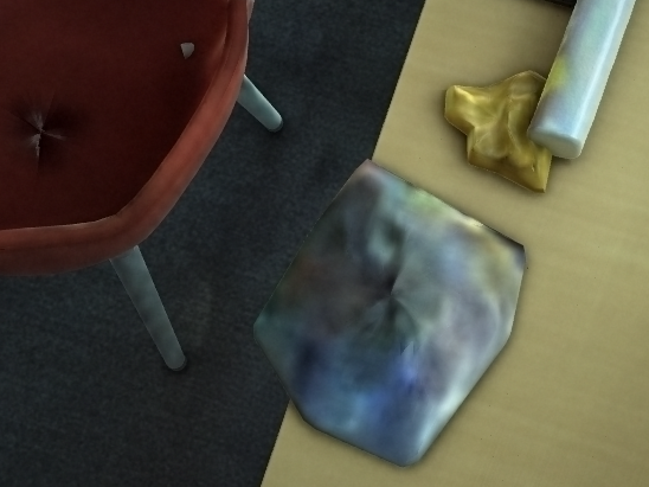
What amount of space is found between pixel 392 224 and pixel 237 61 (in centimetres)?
32.5

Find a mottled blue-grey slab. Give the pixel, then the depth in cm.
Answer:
(332, 328), 136.1 cm

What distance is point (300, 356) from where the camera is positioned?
1361 millimetres

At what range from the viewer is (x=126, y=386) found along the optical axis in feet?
6.934

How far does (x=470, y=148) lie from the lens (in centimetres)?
138.6

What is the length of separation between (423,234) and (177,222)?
86.0 cm

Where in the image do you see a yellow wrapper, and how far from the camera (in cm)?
(507, 146), 137.8 cm

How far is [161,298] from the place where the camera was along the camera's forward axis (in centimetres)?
214.1

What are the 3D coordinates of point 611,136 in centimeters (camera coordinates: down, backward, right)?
(-10.7, -139.2, 28.7)

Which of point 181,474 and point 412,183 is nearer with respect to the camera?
point 412,183

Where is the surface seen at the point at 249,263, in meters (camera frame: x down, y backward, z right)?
(0.031, -2.137, -0.115)

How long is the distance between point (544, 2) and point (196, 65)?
54.9 centimetres

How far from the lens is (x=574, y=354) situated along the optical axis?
1.342m

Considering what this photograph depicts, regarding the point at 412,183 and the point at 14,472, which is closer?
the point at 412,183

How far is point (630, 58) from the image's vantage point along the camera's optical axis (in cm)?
141.0

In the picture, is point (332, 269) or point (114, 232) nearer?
point (332, 269)

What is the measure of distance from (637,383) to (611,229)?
15.4 centimetres

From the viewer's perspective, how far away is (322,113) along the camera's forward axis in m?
2.183

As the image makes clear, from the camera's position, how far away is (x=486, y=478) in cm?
132.4
